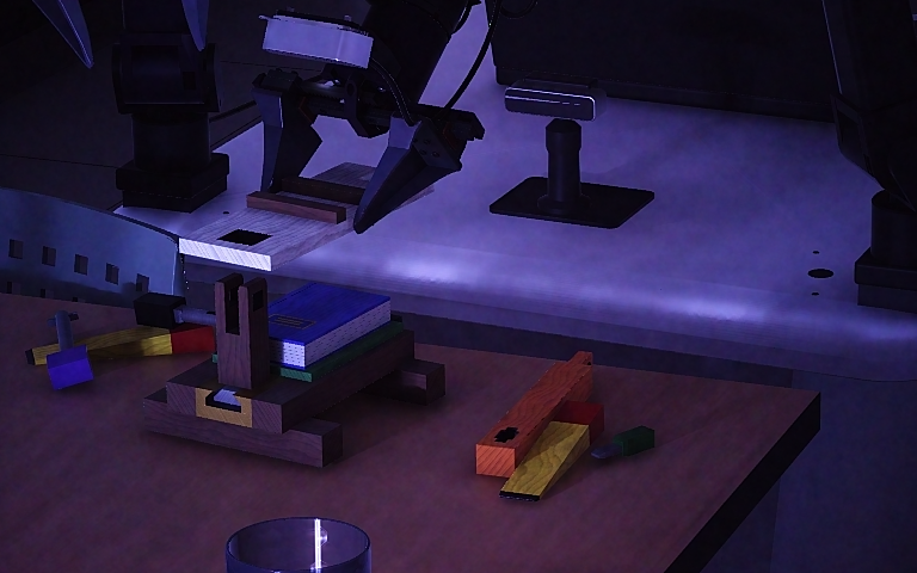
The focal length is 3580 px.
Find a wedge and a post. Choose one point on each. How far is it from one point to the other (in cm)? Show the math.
Wedge: pixel (582, 423), depth ≈ 230.8 cm
Post: pixel (244, 361), depth ≈ 229.5 cm
Offset across the image ≈ 22.1 cm
Depth offset = 230.8 - 229.5 = 1.3 cm
Total distance = √(offset across the image² + depth offset²) = √(22.1² + 1.3²) = 22.1 cm
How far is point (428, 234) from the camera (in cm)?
274.9
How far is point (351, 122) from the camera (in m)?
2.362
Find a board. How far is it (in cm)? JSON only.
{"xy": [307, 211], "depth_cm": 231.0}
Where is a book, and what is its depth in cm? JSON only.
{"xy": [331, 319], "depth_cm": 235.2}
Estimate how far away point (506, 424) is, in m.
2.295
